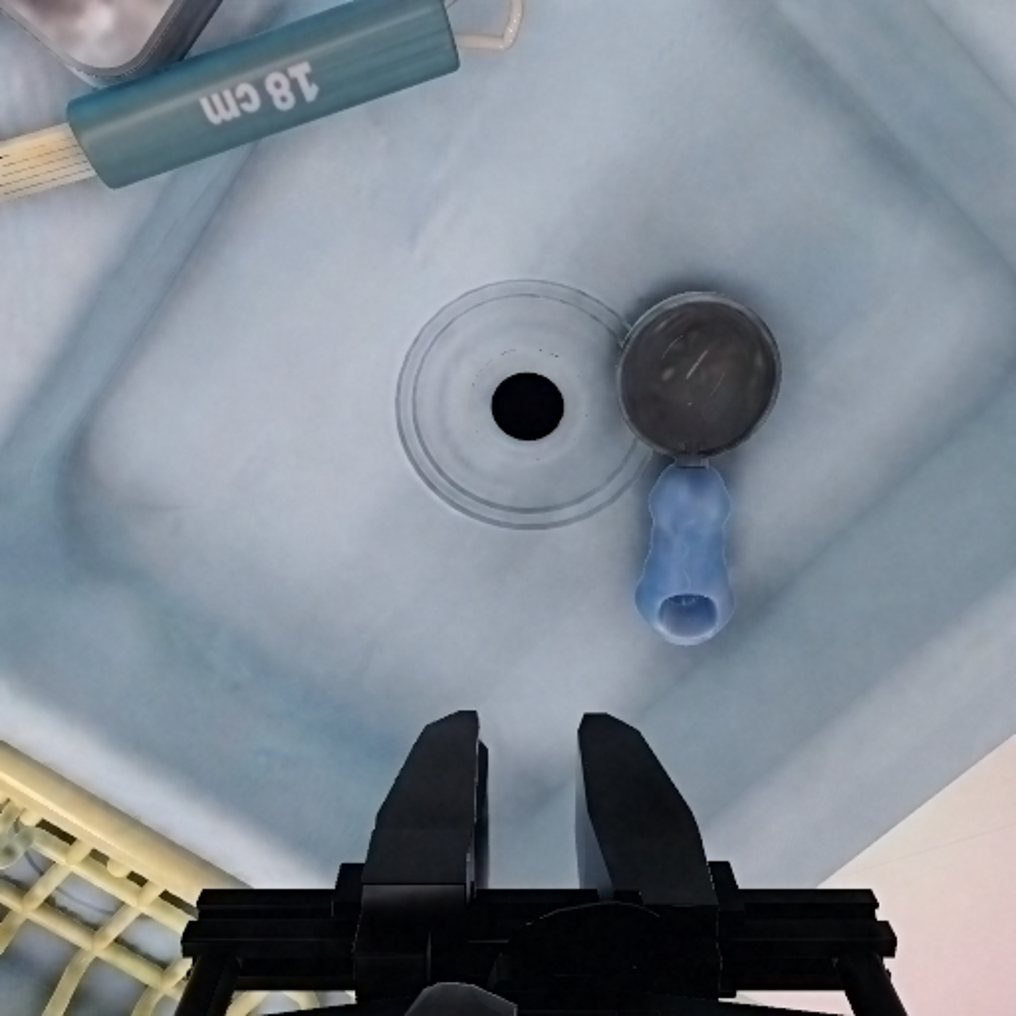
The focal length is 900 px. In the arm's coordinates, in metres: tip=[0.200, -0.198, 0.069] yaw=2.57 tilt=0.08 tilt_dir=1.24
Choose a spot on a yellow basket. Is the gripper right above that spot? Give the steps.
Yellow basket: pixel (58, 804)
Spot straight below the gripper: (519, 575)
Gap right in the image ≈ -0.099 m
Gap up in the image ≈ -0.018 m
Image right, in the arm's axes = (cos(yaw), sin(yaw)) = (cos(2.57), sin(2.57)) = (-0.841, 0.541)
Image up, in the arm's axes = (-sin(yaw), cos(yaw)) = (-0.541, -0.841)
Move = gap right * image right + gap up * image up = -0.099 * (-0.841, 0.541) + (-0.018) * (-0.541, -0.841) = (0.093, -0.038) m
New position = tip + move = (0.200, -0.198) + (0.093, -0.038) = (0.293, -0.236) m
Length of the move = sqrt(0.093^2 + (-0.038)^2) = 0.100 m
Lined up (within 0.02 m)? 0.100 >= 0.02, so no
